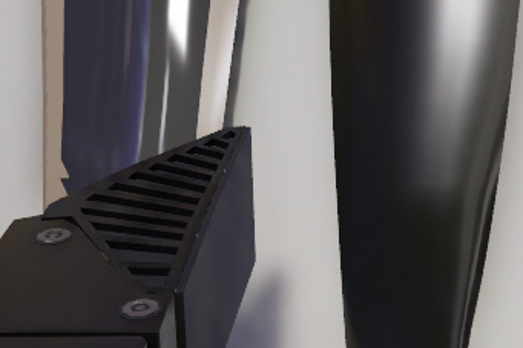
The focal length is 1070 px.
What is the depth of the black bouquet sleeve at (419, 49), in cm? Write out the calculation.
Actual size ≈ 4.7 cm
Edges: (330, 49), (514, 49)
Apparent size = 514 − 330 = 184 px
Distance from the camera = focal length × actual size / apparent size = 1070 × 4.7 / 184 = 27.3 cm
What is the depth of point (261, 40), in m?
0.273
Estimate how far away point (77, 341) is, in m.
0.124
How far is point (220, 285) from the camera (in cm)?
16.6
